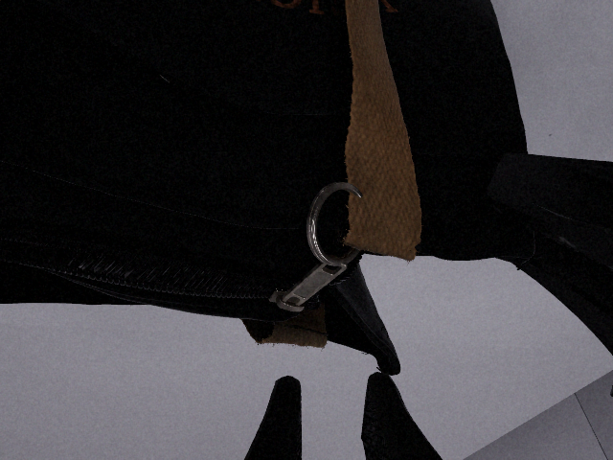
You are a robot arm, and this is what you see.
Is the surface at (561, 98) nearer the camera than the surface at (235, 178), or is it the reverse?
surface at (235, 178)
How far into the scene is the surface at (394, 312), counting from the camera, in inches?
21.2
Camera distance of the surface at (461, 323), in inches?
22.6
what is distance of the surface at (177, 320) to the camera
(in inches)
19.7
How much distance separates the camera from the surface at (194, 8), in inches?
5.1
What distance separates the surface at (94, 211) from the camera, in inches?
4.6
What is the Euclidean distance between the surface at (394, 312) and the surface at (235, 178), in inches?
17.3
